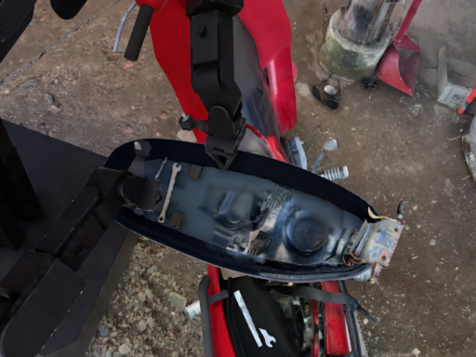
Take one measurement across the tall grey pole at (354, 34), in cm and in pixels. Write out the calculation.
True span ≈ 25.1 cm
Opposite edges: (328, 25), (387, 45)
Apparent span = √((387 - 328)² + (45 - 25)²) = 62 px
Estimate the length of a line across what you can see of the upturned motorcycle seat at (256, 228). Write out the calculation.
True span ≈ 25.6 cm
Opposite edges: (243, 274), (278, 159)
Apparent span = √((278 - 243)² + (274 - 159)²) = 120 px
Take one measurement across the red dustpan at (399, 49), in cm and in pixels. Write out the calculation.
True span ≈ 31.5 cm
Opposite edges: (393, 87), (407, 11)
Apparent span = √((407 - 393)² + (87 - 11)²) = 77 px
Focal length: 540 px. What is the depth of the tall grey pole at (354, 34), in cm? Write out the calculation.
Depth = focal length · true span / apparent span = 540 · 25.1 / 62 = 218.6 cm
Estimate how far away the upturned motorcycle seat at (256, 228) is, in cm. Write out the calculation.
Depth = focal length · true span / apparent span = 540 · 25.6 / 120 = 115.2 cm
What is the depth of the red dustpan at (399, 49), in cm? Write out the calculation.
Depth = focal length · true span / apparent span = 540 · 31.5 / 77 = 220.9 cm
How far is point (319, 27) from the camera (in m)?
2.430
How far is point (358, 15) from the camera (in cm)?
207.7
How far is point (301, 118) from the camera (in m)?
2.179
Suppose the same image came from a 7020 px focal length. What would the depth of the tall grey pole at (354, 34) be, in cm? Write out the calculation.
Depth = focal length · true span / apparent span = 7020 · 25.1 / 62 = 2842.0 cm
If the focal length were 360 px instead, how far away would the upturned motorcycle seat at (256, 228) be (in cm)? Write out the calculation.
Depth = focal length · true span / apparent span = 360 · 25.6 / 120 = 76.8 cm
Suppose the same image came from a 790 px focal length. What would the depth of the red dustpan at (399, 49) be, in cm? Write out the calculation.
Depth = focal length · true span / apparent span = 790 · 31.5 / 77 = 323.2 cm
